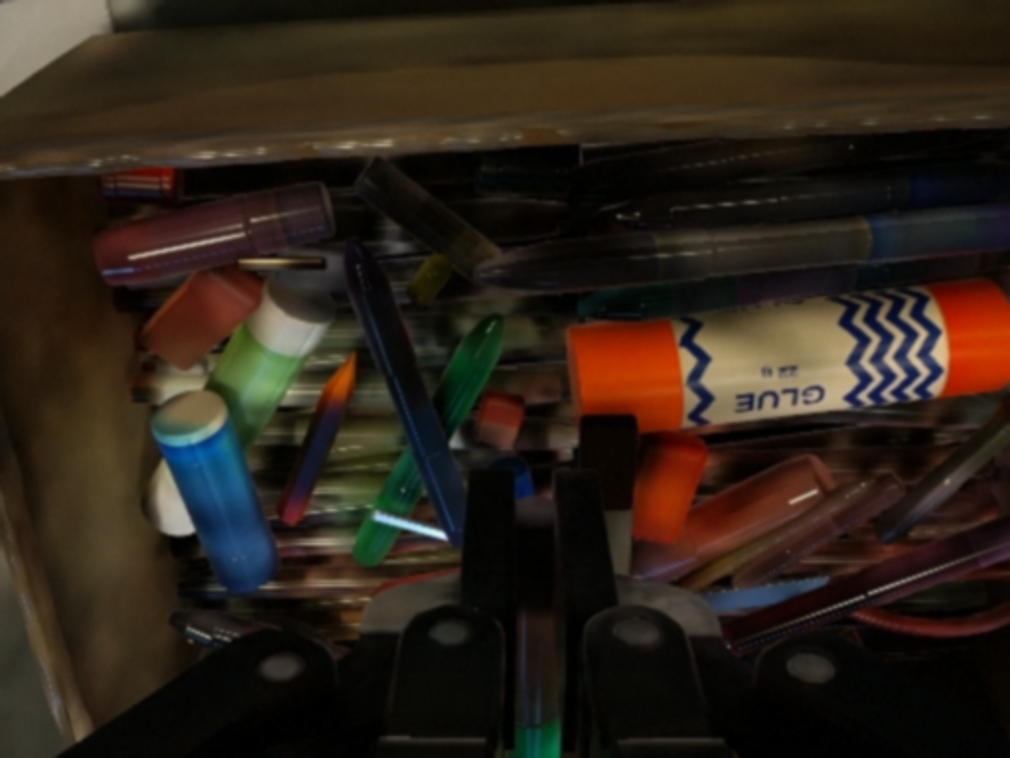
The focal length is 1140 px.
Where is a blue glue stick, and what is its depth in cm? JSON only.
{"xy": [212, 445], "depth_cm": 24.0}
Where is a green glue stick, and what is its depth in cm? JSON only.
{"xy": [281, 334], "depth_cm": 23.8}
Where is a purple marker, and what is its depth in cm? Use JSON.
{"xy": [121, 257], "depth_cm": 22.5}
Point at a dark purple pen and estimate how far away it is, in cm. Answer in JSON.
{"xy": [807, 616], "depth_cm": 27.1}
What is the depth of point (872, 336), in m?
0.247
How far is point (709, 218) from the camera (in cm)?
22.9
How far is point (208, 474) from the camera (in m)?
0.244
